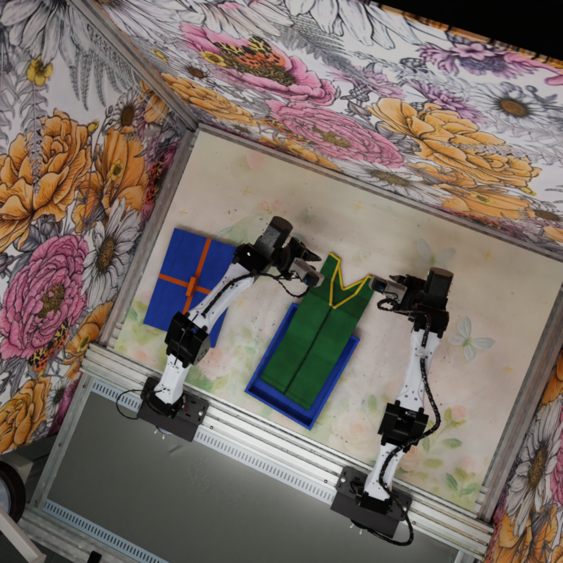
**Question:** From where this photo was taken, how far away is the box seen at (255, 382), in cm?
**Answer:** Roughly 164 centimeters from the viewpoint.

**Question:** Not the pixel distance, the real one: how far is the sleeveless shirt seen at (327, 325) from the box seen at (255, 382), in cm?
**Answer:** Just about 27 centimeters.

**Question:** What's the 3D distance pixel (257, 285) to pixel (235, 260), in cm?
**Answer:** Roughly 31 centimeters in a straight line.

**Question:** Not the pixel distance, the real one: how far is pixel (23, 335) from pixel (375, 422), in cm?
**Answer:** Around 94 centimeters.

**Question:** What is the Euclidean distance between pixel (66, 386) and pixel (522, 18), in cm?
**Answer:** I get 222 centimeters.

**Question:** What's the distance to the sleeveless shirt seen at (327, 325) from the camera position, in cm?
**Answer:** About 157 centimeters from the camera.

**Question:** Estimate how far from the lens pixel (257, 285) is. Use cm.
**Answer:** Maybe 166 centimeters.

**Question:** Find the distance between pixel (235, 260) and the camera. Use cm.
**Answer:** The depth is 136 centimeters.

